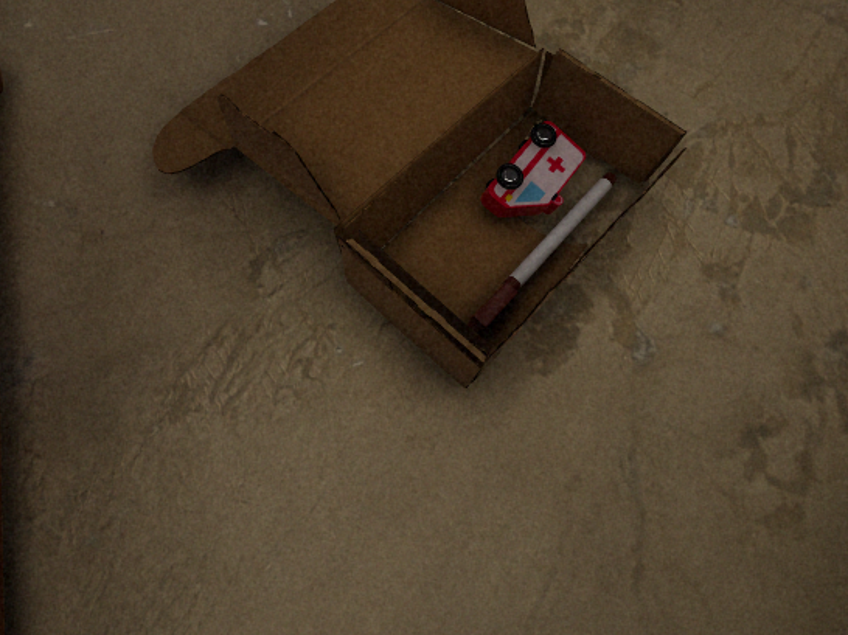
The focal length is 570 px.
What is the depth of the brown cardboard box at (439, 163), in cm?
36.8
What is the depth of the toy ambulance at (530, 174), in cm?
34.4
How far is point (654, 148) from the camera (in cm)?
33.8
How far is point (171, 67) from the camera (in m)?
0.40
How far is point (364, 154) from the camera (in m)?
0.32
